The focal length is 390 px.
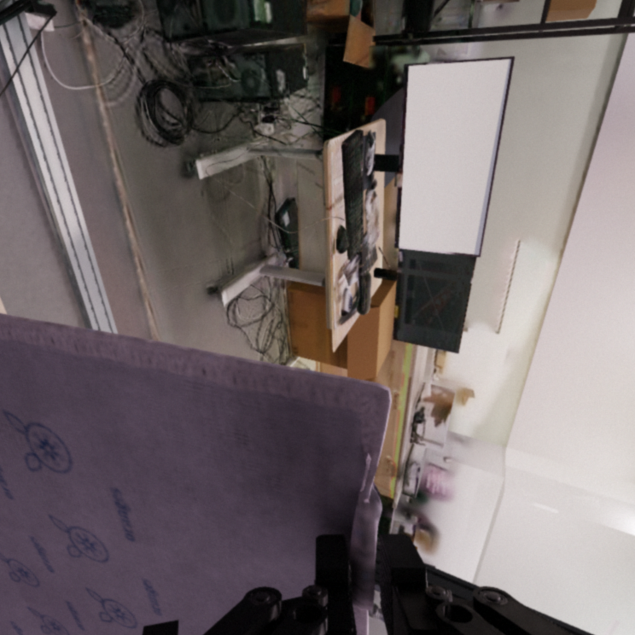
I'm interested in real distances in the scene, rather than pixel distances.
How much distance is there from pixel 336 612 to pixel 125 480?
0.280 ft

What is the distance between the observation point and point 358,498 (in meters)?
0.10

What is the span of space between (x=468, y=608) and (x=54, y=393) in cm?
12.2

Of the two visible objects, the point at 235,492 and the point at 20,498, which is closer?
the point at 235,492

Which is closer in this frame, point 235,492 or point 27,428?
point 235,492

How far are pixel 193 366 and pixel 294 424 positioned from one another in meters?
0.03

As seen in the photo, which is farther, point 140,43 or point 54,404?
point 140,43

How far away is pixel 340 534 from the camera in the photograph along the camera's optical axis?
10.5 cm

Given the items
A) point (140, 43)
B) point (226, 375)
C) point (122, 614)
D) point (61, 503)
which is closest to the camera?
point (226, 375)

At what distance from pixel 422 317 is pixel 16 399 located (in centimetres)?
173.8

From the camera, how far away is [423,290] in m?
1.70

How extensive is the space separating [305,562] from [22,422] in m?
0.10

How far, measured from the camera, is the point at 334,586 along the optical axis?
0.09 metres

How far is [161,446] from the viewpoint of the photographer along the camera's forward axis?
0.12m

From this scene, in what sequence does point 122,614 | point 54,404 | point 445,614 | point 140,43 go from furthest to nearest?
point 140,43 > point 122,614 > point 54,404 > point 445,614

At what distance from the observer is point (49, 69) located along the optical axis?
1.03 meters

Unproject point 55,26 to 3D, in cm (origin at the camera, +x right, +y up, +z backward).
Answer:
(-68.2, 76.0, -102.2)

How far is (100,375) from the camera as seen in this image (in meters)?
0.11

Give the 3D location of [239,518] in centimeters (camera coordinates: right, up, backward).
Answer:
(-2.3, -6.0, -11.8)

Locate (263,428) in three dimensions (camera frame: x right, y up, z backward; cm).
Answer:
(-1.3, -2.8, -9.8)

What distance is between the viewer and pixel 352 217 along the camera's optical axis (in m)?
1.46

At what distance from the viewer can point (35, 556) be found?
0.604 ft

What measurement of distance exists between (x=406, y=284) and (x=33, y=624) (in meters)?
1.62
